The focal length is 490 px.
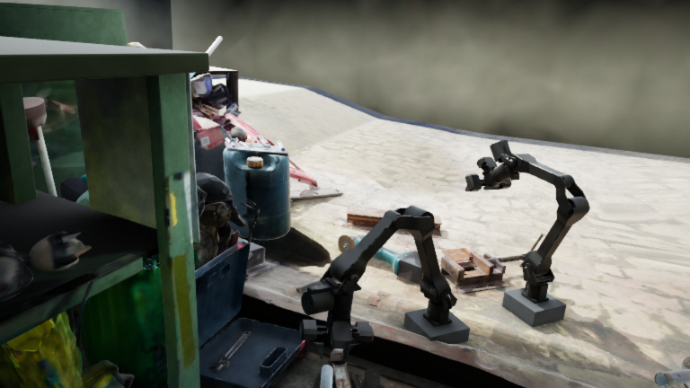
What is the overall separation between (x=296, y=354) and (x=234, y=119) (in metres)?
1.523

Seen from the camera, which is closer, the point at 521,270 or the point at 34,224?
the point at 34,224

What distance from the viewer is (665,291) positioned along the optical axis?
1.882 m

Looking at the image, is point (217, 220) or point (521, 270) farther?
point (521, 270)

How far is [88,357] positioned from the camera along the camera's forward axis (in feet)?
4.125

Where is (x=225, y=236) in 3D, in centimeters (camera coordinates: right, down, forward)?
(-39.8, 14.2, 163.3)

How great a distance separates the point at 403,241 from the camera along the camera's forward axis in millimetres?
2227

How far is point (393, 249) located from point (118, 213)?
126.1 centimetres

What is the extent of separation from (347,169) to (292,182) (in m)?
0.595

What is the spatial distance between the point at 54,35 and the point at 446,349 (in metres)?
1.843

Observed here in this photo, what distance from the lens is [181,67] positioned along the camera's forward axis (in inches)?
34.18

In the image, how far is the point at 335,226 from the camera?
7.583ft

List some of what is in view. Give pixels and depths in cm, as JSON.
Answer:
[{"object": "rusty bench vise", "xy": [464, 276], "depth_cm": 182.5}, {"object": "blue tool case", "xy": [252, 362], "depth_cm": 137.9}]

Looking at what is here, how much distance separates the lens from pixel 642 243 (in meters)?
2.355

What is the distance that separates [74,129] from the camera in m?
2.051

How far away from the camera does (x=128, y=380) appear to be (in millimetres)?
1129

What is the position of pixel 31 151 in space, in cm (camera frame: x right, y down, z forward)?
(-131.0, -17.9, 205.7)

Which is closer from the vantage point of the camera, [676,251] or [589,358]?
[589,358]
